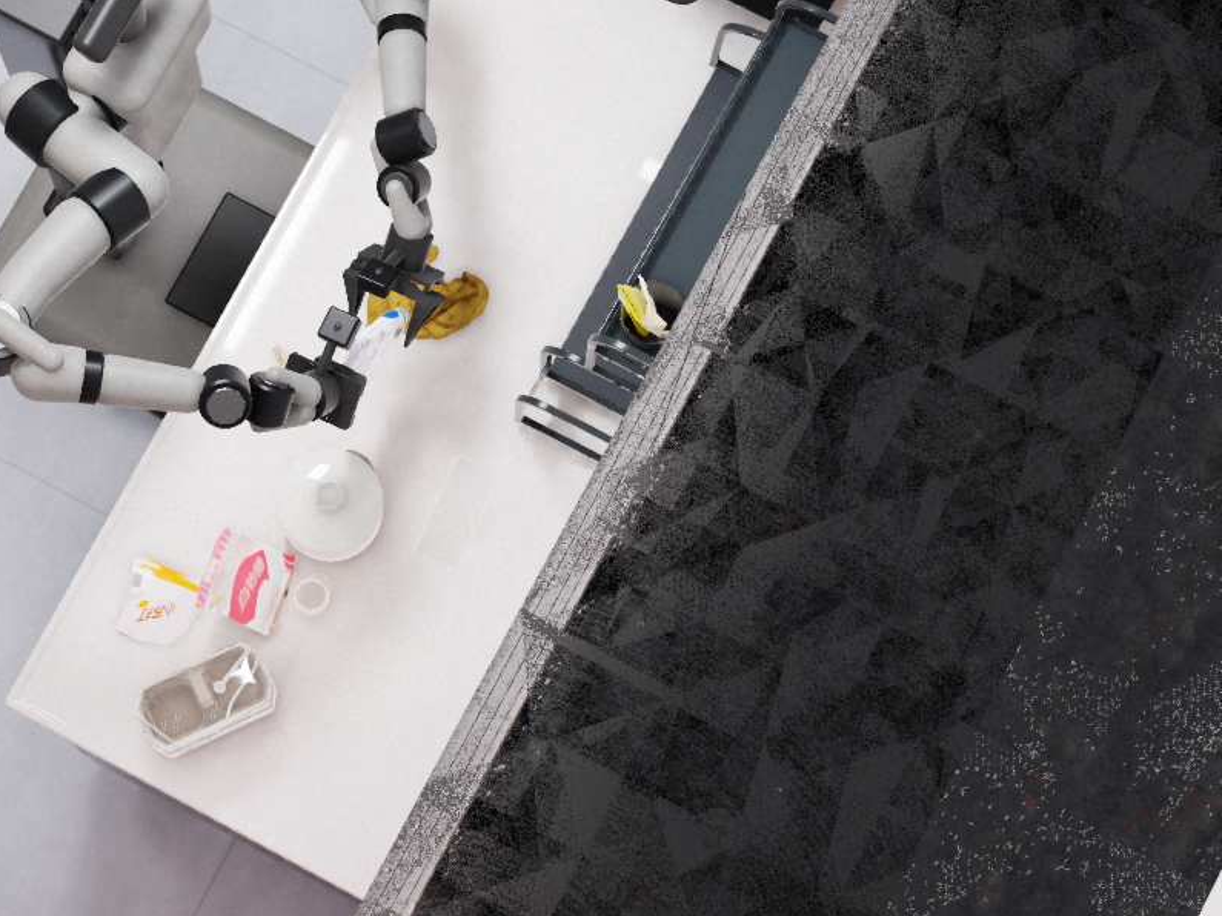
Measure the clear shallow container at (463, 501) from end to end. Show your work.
Real size: about 14.3 cm
Opposite edges: (440, 562), (486, 464)
Apparent size = sqrt((486 - 440)^2 + (562 - 464)^2) = 108 px
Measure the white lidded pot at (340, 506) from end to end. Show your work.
Real size: about 13.9 cm
Opposite edges: (275, 501), (382, 501)
Apparent size = 382 - 275 = 107 px
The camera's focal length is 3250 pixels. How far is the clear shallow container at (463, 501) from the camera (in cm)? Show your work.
Depth = focal length * real size / apparent size = 3250 * 14.3 / 108 = 430.3 cm
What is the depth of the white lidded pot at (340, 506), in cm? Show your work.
Depth = focal length * real size / apparent size = 3250 * 13.9 / 107 = 422.2 cm
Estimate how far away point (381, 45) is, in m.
4.12
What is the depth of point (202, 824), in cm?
503.0
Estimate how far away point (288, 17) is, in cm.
529.3
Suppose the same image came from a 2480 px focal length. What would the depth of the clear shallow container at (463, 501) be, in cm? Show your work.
Depth = focal length * real size / apparent size = 2480 * 14.3 / 108 = 328.4 cm
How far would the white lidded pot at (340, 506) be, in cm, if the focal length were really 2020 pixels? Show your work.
Depth = focal length * real size / apparent size = 2020 * 13.9 / 107 = 262.4 cm
